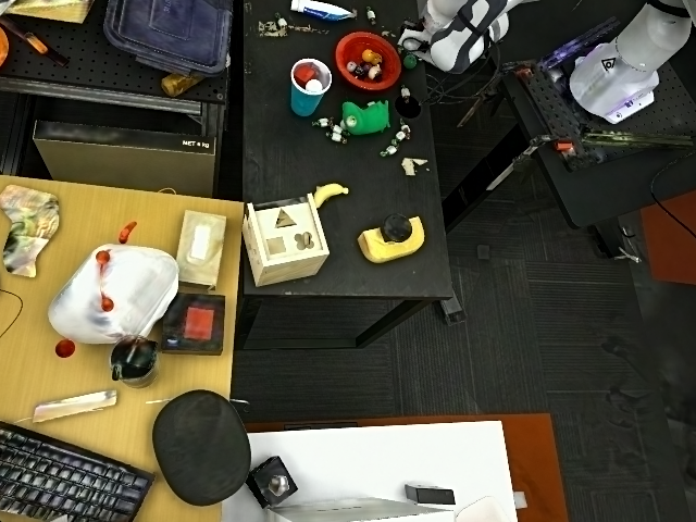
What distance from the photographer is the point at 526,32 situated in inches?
56.61

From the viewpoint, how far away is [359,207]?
1.35m

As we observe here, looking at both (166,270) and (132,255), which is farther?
(166,270)

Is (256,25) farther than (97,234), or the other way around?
(256,25)

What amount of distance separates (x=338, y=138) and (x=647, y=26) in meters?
0.69

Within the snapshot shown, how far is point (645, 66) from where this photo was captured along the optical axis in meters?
1.21

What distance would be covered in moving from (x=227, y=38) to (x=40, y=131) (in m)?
0.49

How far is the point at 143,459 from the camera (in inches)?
40.60

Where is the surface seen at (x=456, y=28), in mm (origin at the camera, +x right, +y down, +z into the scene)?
(212, -458, 1110)

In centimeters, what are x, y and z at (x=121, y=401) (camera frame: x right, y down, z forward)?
(-43.7, 27.2, 105.4)

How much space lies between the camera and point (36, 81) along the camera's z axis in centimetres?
116.9

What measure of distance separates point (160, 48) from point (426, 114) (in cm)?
69.5

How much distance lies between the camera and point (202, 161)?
1.40 meters

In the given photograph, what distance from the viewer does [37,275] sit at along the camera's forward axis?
42.85 inches

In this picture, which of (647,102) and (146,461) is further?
(647,102)

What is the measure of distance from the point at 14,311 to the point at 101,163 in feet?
1.58

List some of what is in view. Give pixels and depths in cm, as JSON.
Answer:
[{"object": "wooden shape sorter cube", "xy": [264, 238], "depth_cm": 112.6}, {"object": "red-orange bowl", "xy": [362, 42], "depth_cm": 148.0}, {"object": "blue cup", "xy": [309, 100], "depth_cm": 131.8}, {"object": "white plush toy", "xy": [111, 298], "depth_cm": 92.5}, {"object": "black oval case", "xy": [189, 457], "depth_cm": 98.9}, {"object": "black keyboard", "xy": [45, 482], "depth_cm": 95.4}]

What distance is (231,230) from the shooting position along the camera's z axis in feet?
4.02
